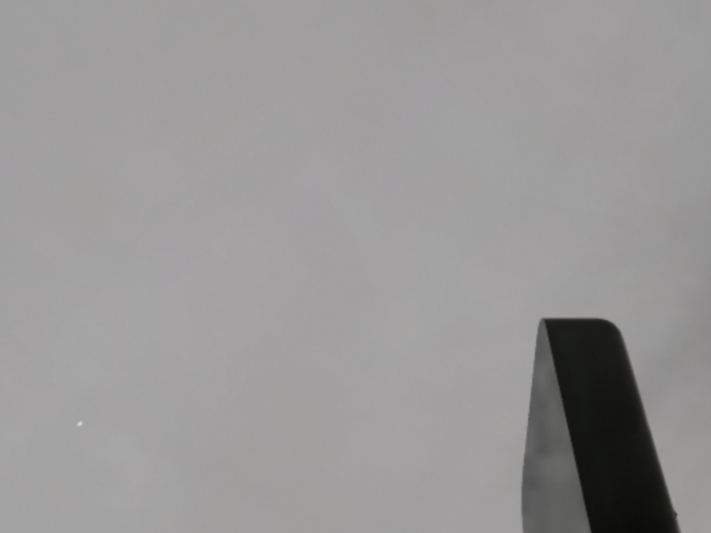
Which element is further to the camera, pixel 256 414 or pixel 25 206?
pixel 256 414

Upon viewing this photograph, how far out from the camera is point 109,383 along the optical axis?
239 mm

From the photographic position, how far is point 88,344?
0.233 metres

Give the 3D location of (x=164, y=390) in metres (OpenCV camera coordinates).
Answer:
(-0.029, 0.019, 0.243)

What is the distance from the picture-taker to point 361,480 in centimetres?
26.9

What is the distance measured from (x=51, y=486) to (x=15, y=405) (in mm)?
18

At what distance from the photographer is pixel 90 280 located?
227 millimetres

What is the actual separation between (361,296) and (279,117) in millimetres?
37

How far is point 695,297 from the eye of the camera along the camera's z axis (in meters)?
0.266

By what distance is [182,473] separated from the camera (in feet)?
0.836

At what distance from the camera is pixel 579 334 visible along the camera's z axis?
4.83 inches

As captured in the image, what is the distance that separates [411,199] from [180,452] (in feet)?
0.184

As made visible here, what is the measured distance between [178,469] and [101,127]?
6.6 cm

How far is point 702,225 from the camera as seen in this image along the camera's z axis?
257mm

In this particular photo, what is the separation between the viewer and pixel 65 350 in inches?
9.17

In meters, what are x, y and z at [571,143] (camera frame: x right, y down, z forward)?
(0.032, -0.018, 0.238)

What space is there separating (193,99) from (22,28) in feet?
0.084

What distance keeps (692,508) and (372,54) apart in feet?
0.417

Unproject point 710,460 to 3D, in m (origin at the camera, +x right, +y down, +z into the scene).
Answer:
(0.065, 0.036, 0.294)
